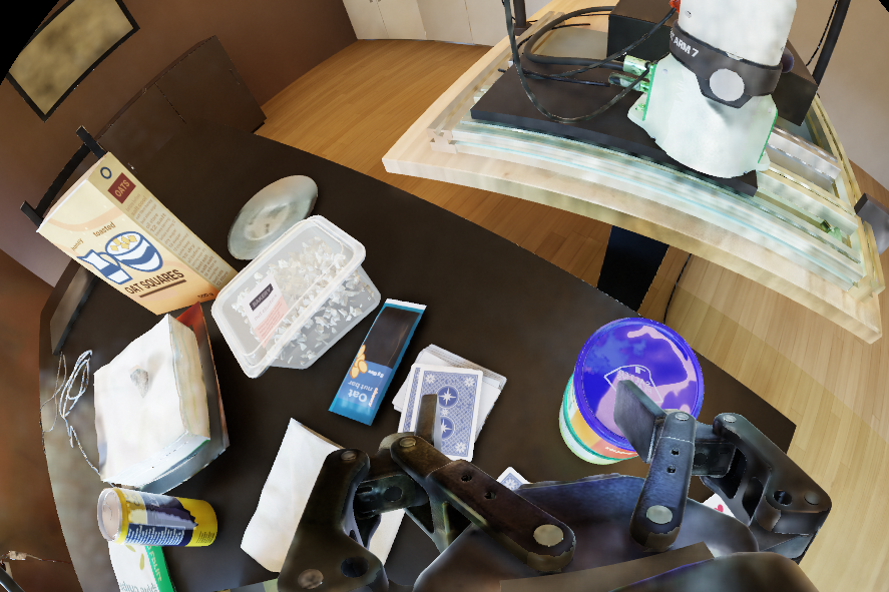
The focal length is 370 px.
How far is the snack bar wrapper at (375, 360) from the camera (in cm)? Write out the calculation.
Real span ≈ 13.7 cm
Edge pixels: (349, 417), (404, 301)
Span in the image = √((404 − 349)² + (417 − 301)²) = 128 px
Distance = focal length × real span ÷ span in the image = 370 × 13.7 ÷ 128 = 39.6 cm
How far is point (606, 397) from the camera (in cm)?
21.2
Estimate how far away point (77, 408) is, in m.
0.458
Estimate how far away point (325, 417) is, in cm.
37.0
